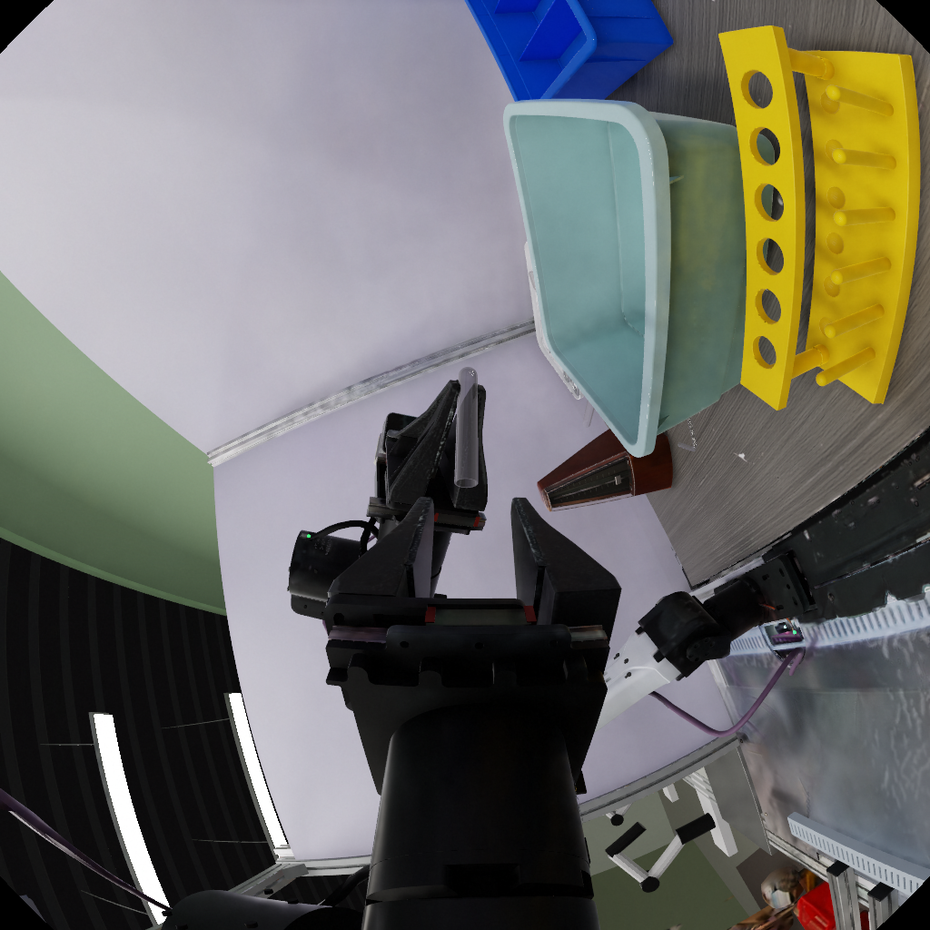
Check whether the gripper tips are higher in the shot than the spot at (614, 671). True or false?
True.
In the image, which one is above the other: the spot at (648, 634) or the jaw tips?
The jaw tips.
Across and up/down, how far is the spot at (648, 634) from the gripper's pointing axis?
Right 19.9 centimetres / down 22.0 centimetres.
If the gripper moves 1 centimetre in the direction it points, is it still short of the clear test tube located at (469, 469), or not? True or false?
True.
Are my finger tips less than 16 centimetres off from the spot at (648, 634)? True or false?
False.
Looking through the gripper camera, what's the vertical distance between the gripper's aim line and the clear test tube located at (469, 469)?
Up 1.9 centimetres.
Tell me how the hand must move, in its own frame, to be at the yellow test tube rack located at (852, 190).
Right 23.0 centimetres / up 20.2 centimetres / forward 0.6 centimetres.
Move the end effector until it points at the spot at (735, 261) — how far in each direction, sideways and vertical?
Right 19.0 centimetres / up 15.3 centimetres.
